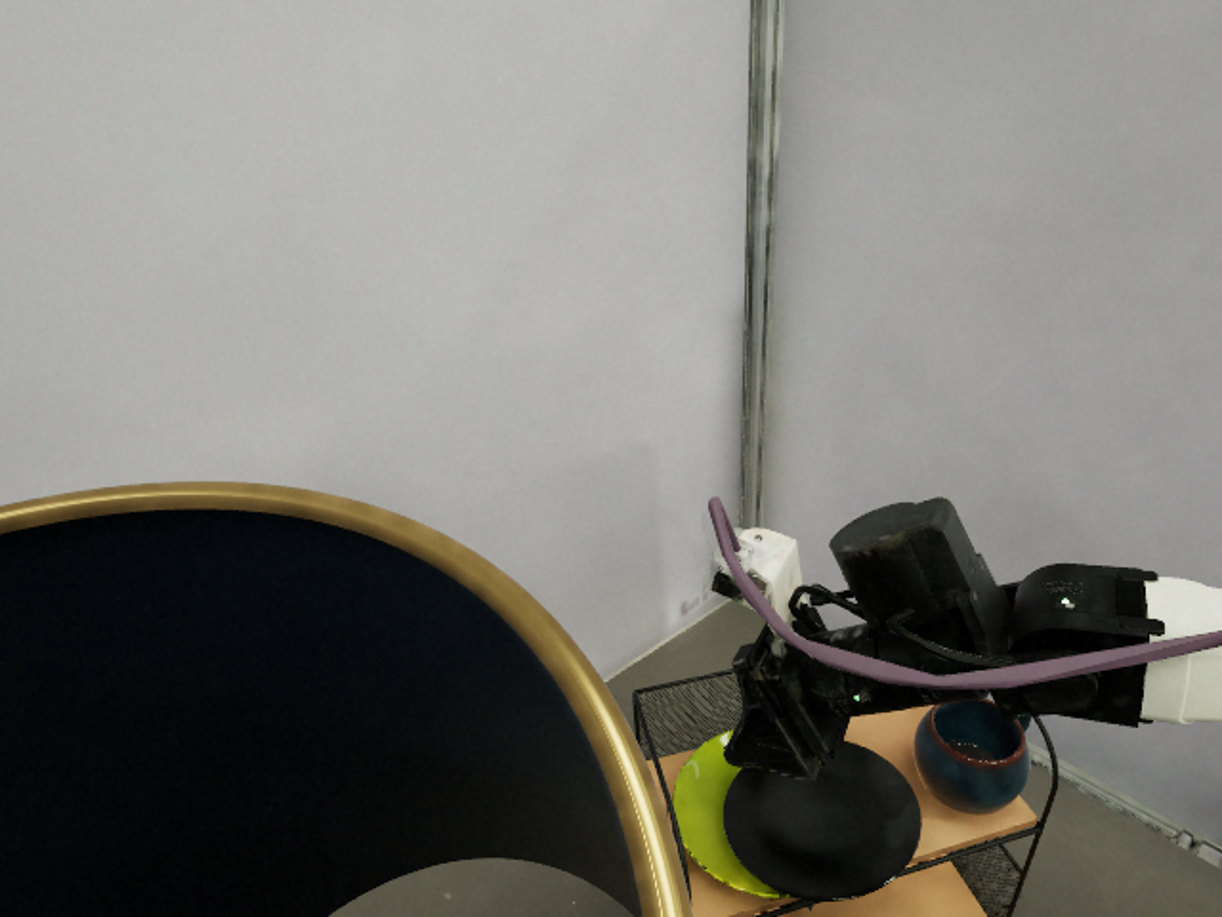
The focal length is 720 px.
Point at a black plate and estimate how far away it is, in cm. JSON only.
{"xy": [814, 845], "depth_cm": 52.9}
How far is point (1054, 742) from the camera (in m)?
0.903
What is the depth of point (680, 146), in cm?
77.2
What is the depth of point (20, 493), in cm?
47.7
